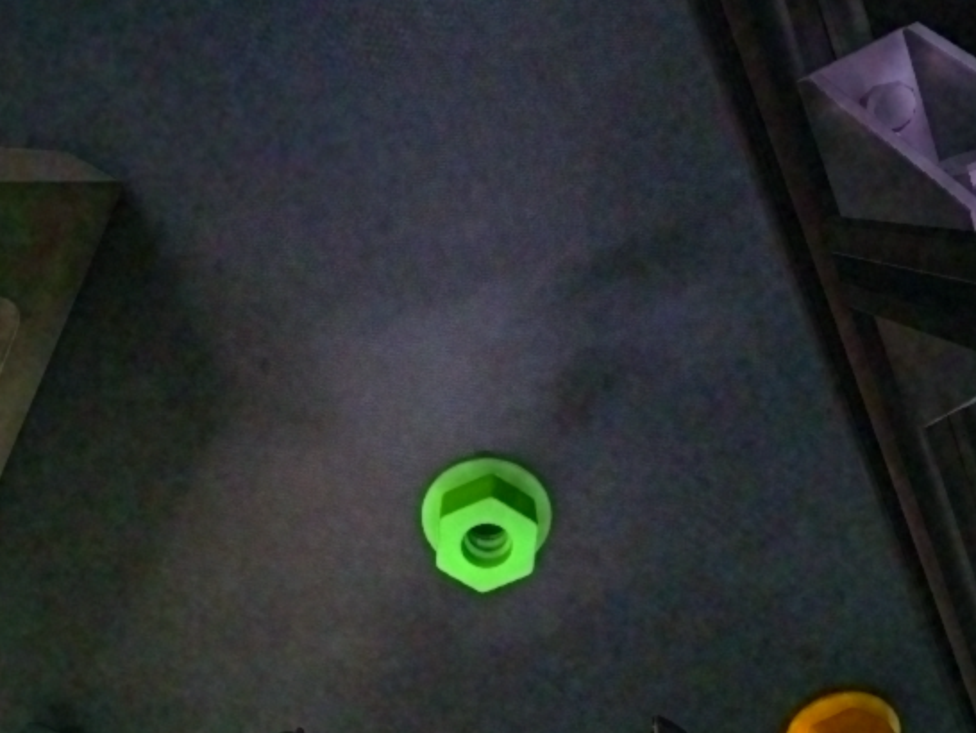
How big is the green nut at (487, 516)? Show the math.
True span ≈ 3.1 cm
Edges: (466, 460), (511, 581)
Span in pixels = √((511 - 466)² + (581 - 460)²) = 129 px
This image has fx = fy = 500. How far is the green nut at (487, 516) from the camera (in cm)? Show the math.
Depth = focal length × true span / span in pixels = 500 × 3.1 / 129 = 12.0 cm
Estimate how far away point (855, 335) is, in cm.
10.7
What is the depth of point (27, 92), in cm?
11.0
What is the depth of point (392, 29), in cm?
10.8
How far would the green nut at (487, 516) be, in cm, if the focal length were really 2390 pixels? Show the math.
Depth = focal length × true span / span in pixels = 2390 × 3.1 / 129 = 57.4 cm
